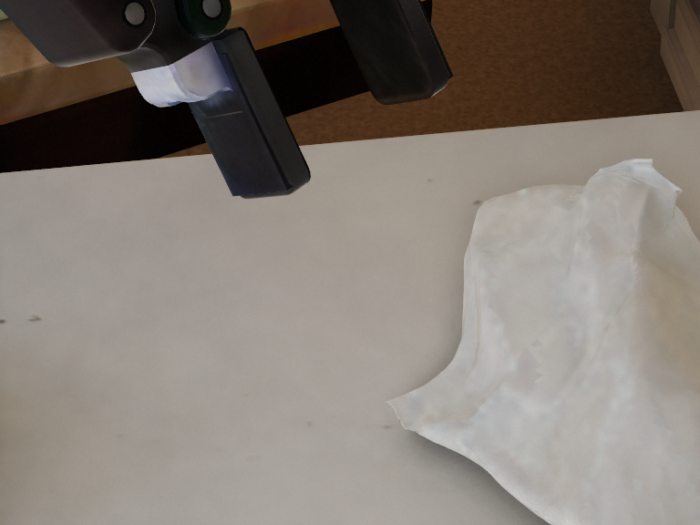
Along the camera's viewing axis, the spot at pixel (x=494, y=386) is 44.6 centimeters out.
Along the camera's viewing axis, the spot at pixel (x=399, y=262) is 51.4 centimeters out.
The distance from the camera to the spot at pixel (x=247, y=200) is 53.9 centimeters.
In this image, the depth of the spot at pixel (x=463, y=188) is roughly 53.9 centimeters.
